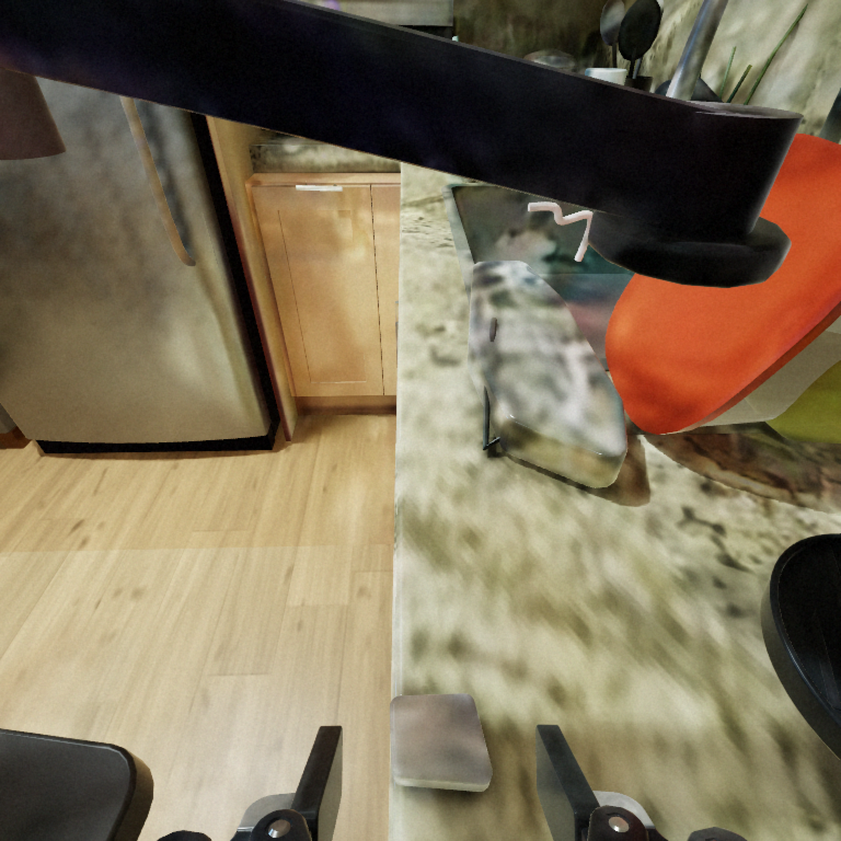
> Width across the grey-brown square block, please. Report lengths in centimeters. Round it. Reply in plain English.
The real-world width of the grey-brown square block is close to 4 cm.
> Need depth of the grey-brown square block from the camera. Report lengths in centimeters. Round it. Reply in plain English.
The depth at the grey-brown square block is 17 cm.
